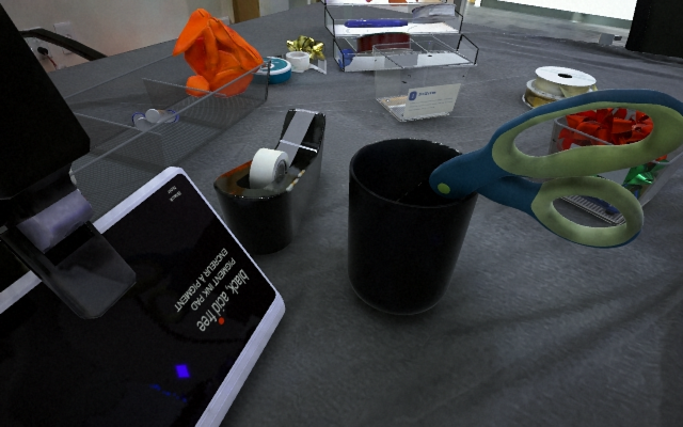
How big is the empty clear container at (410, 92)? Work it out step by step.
Actual size: about 12.3 cm
Edge pixels: (374, 83), (465, 77)
Size in the image = sqrt((465 - 374)^2 + (83 - 77)^2) = 91 px
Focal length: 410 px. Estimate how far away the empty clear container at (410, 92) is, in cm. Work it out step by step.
Distance from the camera = focal length * actual size / size in the image = 410 * 12.3 / 91 = 55.4 cm
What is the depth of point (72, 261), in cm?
13.3
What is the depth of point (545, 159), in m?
0.199
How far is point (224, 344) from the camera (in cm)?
23.2
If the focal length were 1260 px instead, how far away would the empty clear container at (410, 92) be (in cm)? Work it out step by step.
Distance from the camera = focal length * actual size / size in the image = 1260 * 12.3 / 91 = 170.3 cm
